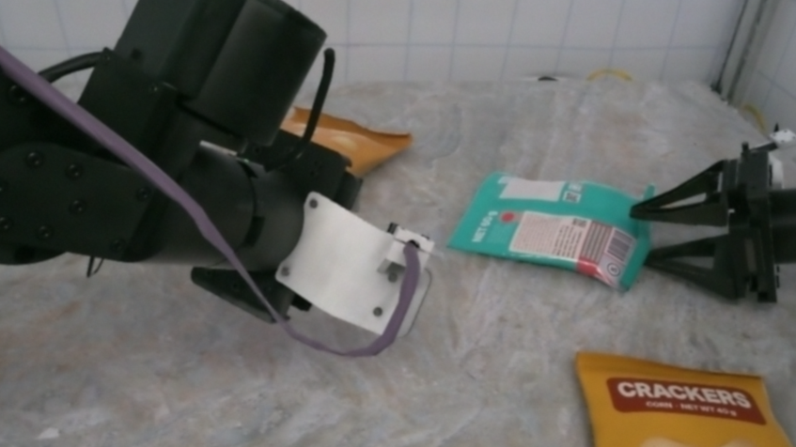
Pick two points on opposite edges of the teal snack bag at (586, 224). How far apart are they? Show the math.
Physical span ≈ 16.4 cm
Opposite edges: (474, 196), (651, 241)
Span in the image = √((651 - 474)² + (241 - 196)²) = 183 px
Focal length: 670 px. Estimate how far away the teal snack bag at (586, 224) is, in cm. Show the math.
Depth = focal length × physical span / span in the image = 670 × 16.4 / 183 = 60.0 cm
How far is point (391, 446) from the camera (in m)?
0.416
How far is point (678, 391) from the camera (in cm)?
43.0
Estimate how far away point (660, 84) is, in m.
0.891
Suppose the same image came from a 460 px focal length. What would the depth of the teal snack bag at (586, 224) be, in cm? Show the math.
Depth = focal length × physical span / span in the image = 460 × 16.4 / 183 = 41.2 cm
